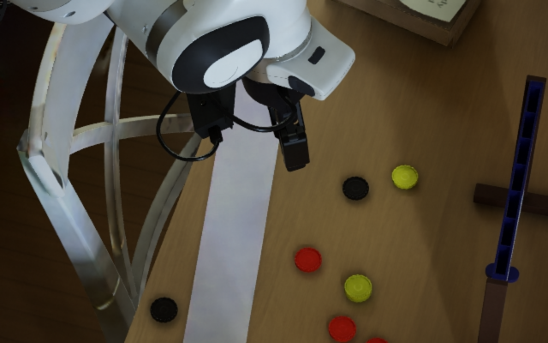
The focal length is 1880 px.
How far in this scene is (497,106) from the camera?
2.346 meters

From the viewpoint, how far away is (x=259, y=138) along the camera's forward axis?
91.45 inches

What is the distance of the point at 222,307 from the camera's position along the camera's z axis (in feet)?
7.184

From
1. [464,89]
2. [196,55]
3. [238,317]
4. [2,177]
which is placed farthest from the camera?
[2,177]

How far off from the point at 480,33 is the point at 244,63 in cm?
61.2

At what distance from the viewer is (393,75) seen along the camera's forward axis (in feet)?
7.793

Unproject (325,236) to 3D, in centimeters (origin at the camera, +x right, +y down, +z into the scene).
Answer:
(6.2, 7.7, 224.3)

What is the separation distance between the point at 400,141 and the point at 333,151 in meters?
0.084

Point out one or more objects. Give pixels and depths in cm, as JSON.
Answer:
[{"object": "red disc", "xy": [309, 260], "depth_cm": 222.0}, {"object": "yellow disc", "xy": [404, 173], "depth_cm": 228.7}, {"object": "chair", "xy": [43, 134], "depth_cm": 212.1}, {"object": "blue gameboard", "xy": [525, 142], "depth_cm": 202.7}]

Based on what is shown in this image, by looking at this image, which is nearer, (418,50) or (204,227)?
(204,227)

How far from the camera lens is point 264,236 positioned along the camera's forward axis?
7.365 feet

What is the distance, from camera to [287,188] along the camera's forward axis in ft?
7.489

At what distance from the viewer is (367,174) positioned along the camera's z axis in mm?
2292

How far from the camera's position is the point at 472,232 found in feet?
7.358

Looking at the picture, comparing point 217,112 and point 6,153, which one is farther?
point 6,153

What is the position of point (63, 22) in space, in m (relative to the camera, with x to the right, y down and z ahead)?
(-0.189, -0.134, 1.692)

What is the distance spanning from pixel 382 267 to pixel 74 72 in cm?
43.1

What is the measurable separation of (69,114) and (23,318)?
890 millimetres
